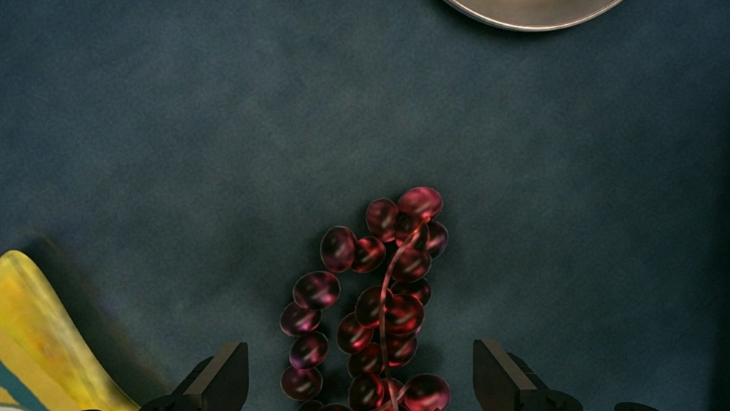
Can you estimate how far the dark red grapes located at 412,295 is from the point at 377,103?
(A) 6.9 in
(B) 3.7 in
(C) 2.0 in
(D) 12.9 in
(B) 3.7 in
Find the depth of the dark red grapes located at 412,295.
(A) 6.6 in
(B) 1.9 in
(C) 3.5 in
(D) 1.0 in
(A) 6.6 in
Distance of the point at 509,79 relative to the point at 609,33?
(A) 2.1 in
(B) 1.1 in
(A) 2.1 in
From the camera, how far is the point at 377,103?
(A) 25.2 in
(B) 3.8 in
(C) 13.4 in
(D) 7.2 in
(D) 7.2 in
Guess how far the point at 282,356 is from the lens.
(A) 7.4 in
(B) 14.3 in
(A) 7.4 in
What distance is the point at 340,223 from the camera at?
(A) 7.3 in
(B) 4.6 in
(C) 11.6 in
(A) 7.3 in
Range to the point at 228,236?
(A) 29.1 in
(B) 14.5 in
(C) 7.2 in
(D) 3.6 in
(C) 7.2 in
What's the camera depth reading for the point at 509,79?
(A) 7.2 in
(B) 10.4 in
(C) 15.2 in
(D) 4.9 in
(A) 7.2 in
